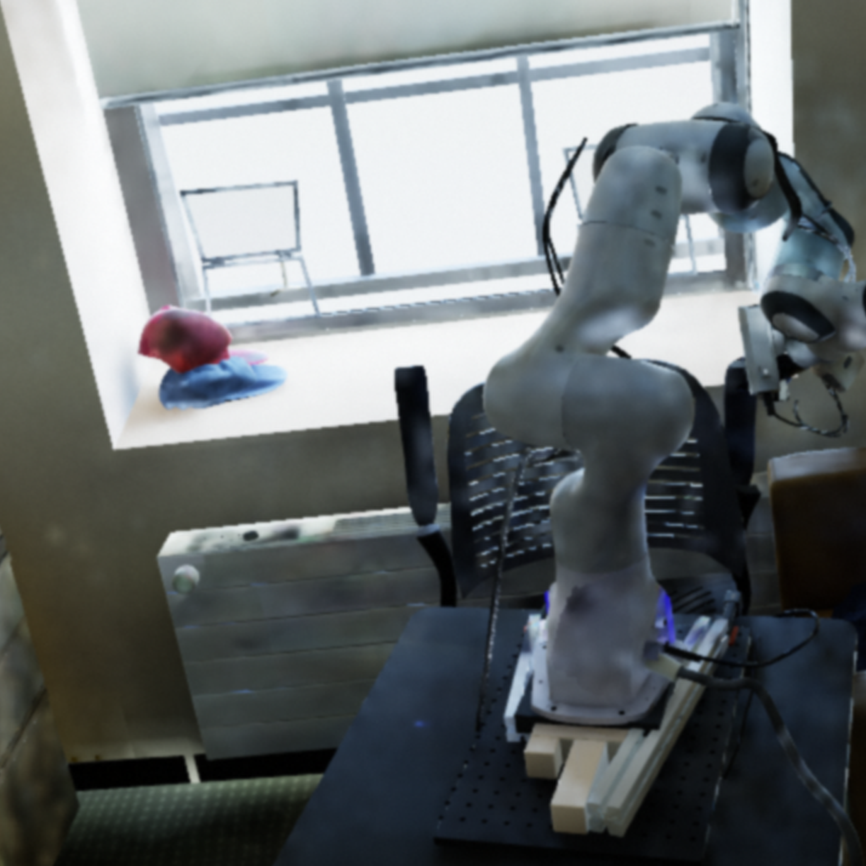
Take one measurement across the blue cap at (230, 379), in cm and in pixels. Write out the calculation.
Physical size ≈ 25.2 cm
Edges: (158, 394), (283, 369)
Size in pixels = √((283 - 158)² + (394 - 369)²) = 127 px
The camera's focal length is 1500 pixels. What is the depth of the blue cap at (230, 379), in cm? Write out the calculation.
Depth = focal length × physical size / size in pixels = 1500 × 25.2 / 127 = 297.6 cm
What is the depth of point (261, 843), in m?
2.897
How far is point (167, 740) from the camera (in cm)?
306.0
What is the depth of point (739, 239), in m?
3.043
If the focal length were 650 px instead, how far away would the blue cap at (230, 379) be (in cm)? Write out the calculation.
Depth = focal length × physical size / size in pixels = 650 × 25.2 / 127 = 129.0 cm
